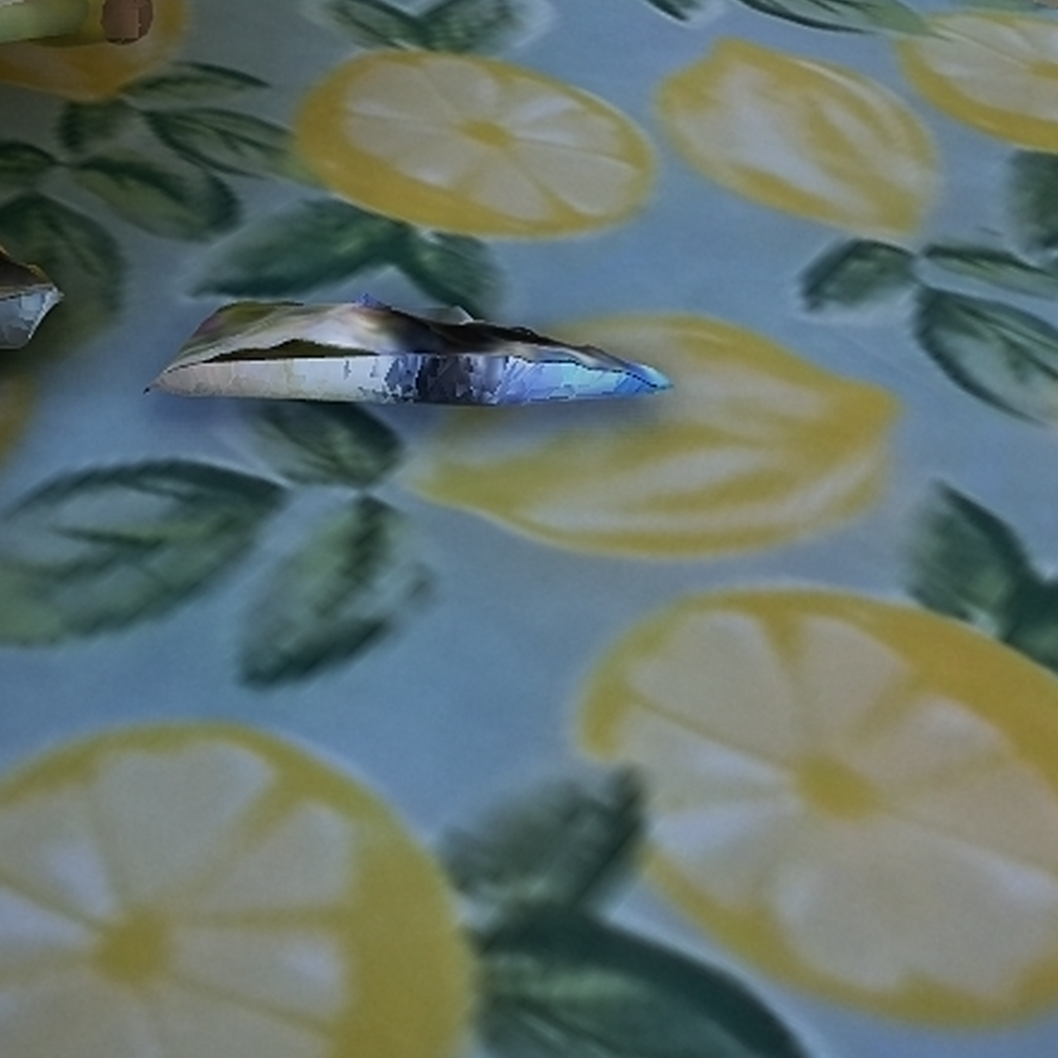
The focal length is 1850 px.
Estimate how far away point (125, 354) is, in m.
0.32
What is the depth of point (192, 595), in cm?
27.4
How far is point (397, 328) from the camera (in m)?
0.31
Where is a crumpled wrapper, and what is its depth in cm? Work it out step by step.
Location: (247, 330)
Opposite edges: (187, 341), (623, 358)
Size in pixels = √((623 − 187)² + (358 − 341)²) = 436 px
Physical size ≈ 7.4 cm
Distance = focal length × physical size ÷ size in pixels = 1850 × 7.4 ÷ 436 = 31.4 cm
